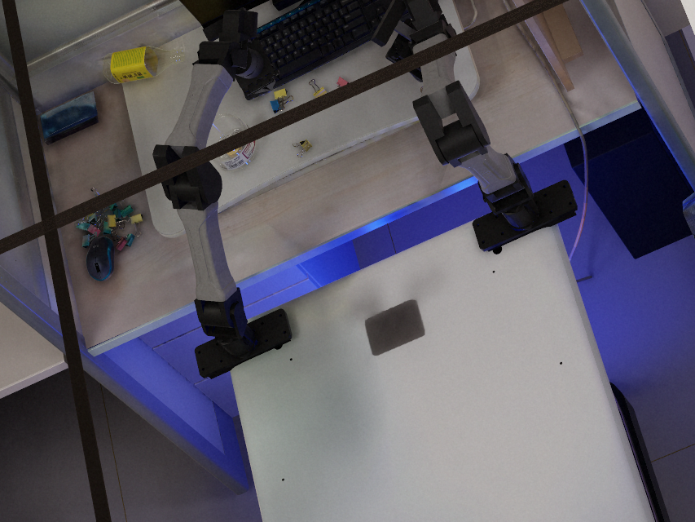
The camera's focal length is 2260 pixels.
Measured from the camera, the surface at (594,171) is 15.4 ft away.
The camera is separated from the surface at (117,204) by 15.4 ft.
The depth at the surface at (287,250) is 14.7 ft.
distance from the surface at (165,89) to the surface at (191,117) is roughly 1.9 ft
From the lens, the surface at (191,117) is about 13.6 ft away.
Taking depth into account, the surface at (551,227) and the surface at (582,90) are 1.0 ft apart.
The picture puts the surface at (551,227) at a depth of 13.9 ft.
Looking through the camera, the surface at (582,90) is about 14.3 ft away.
